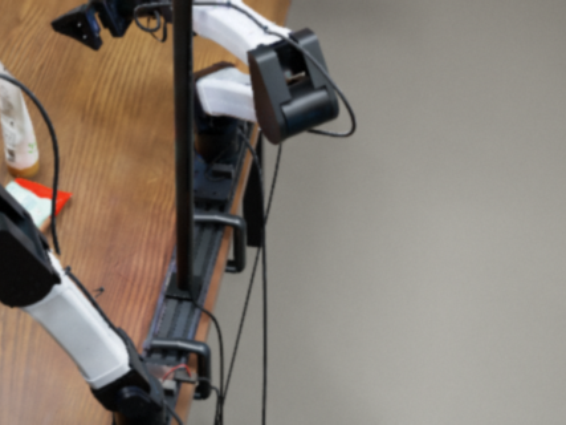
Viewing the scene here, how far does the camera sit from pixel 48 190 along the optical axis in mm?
2194

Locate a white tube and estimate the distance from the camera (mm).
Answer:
[27, 168], 2209 mm

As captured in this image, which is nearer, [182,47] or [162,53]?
[182,47]

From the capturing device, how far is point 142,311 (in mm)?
2048

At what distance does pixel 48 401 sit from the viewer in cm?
193.9

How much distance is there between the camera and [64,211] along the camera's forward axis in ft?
7.149

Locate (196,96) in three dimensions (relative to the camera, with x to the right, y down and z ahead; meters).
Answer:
(-0.122, -0.164, 2.113)

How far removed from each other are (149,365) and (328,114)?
394 mm

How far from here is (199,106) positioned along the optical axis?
212.1 centimetres

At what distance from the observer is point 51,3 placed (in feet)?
8.266

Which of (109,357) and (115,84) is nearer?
(109,357)

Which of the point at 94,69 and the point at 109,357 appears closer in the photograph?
the point at 109,357

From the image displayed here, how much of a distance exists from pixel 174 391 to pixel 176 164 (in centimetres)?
28.6

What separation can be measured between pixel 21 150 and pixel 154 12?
28.3 cm

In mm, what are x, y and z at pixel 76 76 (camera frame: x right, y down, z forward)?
(-331, -217, 2389)

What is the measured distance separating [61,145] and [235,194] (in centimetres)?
28.7

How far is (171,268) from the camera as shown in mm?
2077

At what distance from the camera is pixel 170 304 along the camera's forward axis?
2031 mm
